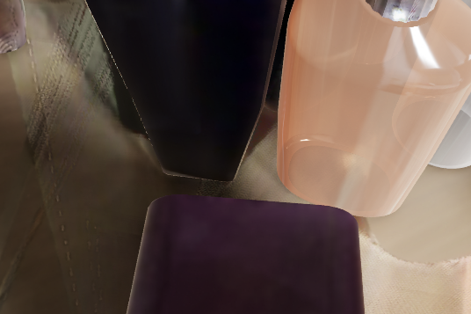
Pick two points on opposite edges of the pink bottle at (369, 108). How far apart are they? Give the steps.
Actual size ≈ 5.5 cm
Edge pixels: (278, 108), (461, 108)
Size in pixels = 461 - 278 = 183 px
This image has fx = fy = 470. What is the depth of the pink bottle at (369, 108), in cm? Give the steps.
Distance = focal length × actual size / size in pixels = 470 × 5.5 / 183 = 14.1 cm
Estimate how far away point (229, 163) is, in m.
0.190
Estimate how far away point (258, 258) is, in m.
0.091
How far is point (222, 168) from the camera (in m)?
0.194
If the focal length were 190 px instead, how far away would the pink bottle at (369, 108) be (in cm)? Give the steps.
Distance = focal length × actual size / size in pixels = 190 × 5.5 / 183 = 5.7 cm
